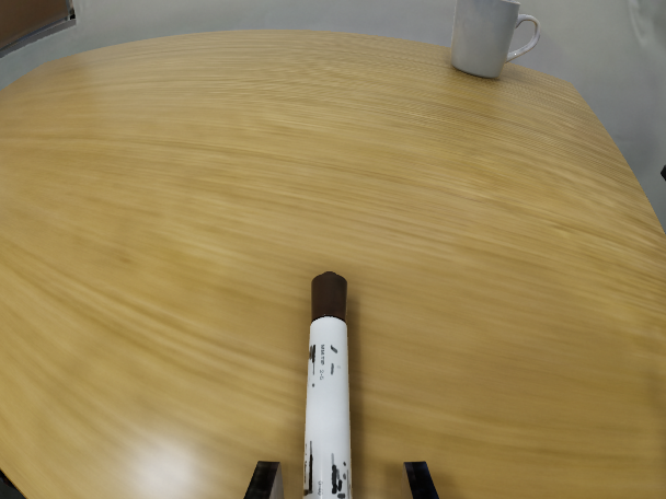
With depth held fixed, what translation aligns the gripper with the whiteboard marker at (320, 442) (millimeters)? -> Left: 8 mm; up: 6 mm.
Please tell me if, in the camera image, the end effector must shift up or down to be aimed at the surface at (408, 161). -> Up.
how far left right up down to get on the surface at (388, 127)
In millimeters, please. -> Right: 41 mm; up: 179 mm.
